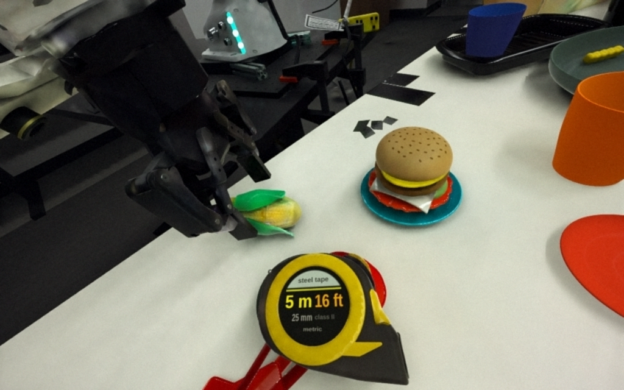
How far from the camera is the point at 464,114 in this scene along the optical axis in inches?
13.75

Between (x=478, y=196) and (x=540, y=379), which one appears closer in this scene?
(x=540, y=379)

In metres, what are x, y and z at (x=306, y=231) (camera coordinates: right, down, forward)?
(-0.005, 0.038, 0.257)

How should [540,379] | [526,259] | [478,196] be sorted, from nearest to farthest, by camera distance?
[540,379], [526,259], [478,196]

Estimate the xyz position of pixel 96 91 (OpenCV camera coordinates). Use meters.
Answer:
(-0.118, -0.057, 0.133)

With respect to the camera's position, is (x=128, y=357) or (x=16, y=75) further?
(x=128, y=357)

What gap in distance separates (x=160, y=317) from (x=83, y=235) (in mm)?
1832

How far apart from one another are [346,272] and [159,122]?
145 mm

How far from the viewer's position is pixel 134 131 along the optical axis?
0.152m

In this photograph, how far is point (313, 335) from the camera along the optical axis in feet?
0.422

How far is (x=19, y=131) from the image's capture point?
6.00 inches

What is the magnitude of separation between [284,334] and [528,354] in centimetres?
15.7

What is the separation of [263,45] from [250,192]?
1.458 ft

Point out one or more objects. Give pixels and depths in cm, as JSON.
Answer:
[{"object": "toy burger", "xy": [405, 155], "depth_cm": 20.8}, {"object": "blue cup", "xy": [484, 37], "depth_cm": 39.4}, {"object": "yellow stick", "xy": [588, 59], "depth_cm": 35.7}]

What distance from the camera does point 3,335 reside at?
1.126m

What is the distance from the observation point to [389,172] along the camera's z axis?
0.218m

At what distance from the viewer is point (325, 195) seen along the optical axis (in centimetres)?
28.8

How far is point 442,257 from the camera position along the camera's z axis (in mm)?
210
